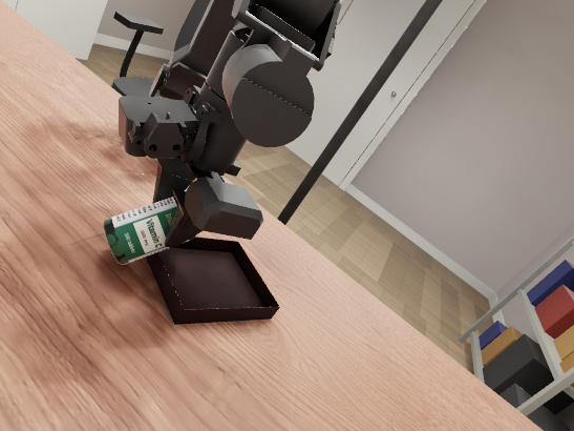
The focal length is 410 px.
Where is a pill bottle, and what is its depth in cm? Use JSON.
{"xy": [157, 217], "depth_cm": 40.2}
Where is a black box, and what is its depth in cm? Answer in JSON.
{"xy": [196, 274], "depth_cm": 47.5}
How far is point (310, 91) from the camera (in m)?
0.272
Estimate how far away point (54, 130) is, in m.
0.556
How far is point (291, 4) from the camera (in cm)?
30.5
